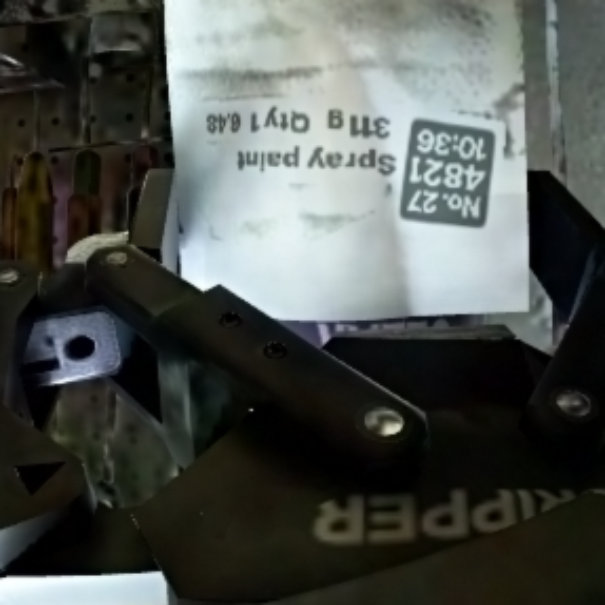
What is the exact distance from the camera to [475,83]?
0.402 feet

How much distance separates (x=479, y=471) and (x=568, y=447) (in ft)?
0.04

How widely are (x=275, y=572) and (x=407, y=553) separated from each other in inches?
0.60

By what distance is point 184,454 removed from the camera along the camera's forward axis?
0.11 metres

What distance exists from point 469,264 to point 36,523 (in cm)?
9.1

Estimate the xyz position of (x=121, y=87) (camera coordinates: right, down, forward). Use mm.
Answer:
(-112, -131, 384)

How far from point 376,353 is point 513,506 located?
0.107ft

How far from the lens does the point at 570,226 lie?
0.453 feet

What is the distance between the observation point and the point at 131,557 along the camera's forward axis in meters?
0.07

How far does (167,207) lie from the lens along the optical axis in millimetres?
133

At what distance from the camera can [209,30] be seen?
13.6 cm

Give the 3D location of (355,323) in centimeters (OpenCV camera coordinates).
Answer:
(1.0, 0.4, 13.1)

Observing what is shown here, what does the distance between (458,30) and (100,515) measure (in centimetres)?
10.7

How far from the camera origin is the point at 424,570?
0.161ft

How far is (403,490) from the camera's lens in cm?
7.9

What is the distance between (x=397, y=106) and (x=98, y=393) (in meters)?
0.33

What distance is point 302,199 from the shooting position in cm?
12.9

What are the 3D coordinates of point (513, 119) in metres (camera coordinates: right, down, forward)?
(0.042, -0.035, 0.123)
